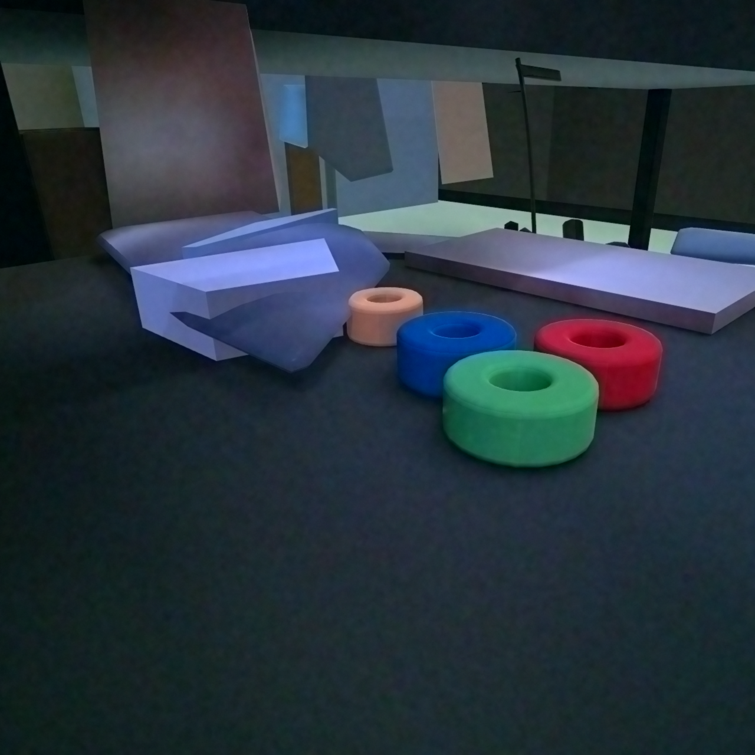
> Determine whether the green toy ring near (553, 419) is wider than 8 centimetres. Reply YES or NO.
NO.
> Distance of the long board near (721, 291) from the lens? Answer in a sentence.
The image puts the long board near (721, 291) at a depth of 23.2 centimetres.
